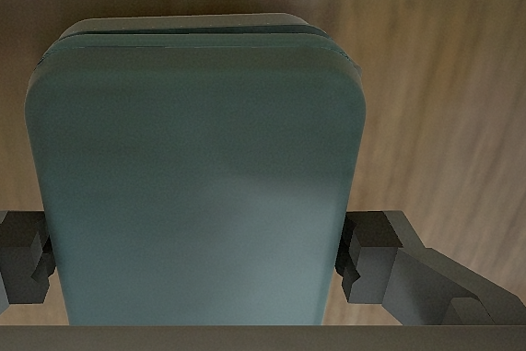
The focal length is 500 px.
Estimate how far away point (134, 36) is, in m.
0.11
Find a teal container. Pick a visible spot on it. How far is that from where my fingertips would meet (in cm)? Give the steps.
Where the fingertips would meet: pixel (195, 228), depth ~ 13.3 cm
Teal container: pixel (217, 216), depth ~ 11.9 cm
Ahead = object depth - fingertip depth = 11.9 - 13.3 = -1.4 cm
Right of the fingertips ~ 0.5 cm
Down from the fingertips ~ -0.4 cm
Total distance = sqrt(ahead**2 + right**2 + down**2) = sqrt((-1.4)**2 + 0.5**2 + (-0.4)**2) = 1.5 cm
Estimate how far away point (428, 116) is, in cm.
16.8
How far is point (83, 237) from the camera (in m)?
0.12
